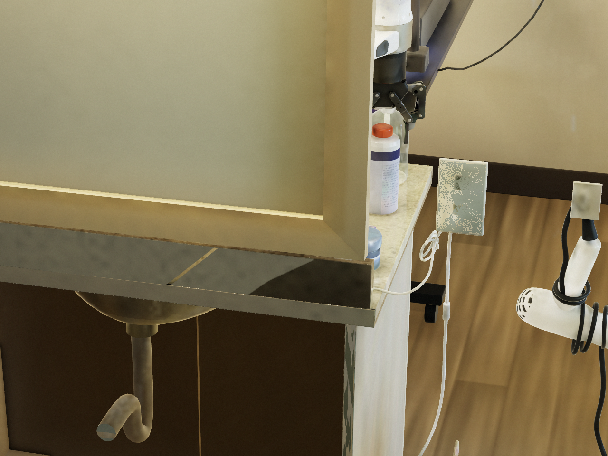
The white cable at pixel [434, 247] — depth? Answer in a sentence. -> I'd say 7.6 feet.
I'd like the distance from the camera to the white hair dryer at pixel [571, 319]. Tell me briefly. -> 7.5 feet.
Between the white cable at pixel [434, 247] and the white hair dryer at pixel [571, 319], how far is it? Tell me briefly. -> 0.7 feet
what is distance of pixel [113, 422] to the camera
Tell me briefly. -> Roughly 8.4 feet from the viewpoint.
